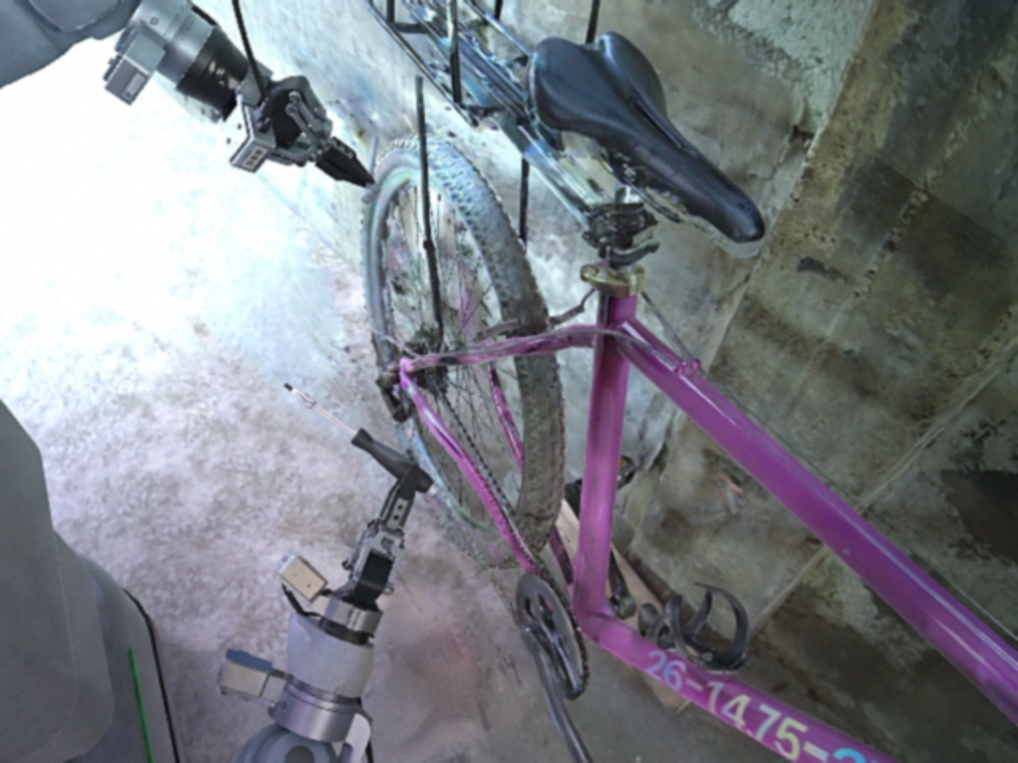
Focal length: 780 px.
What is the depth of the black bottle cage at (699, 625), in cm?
71.9
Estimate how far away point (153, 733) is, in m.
0.954
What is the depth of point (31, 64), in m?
0.700
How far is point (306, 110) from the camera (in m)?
0.722
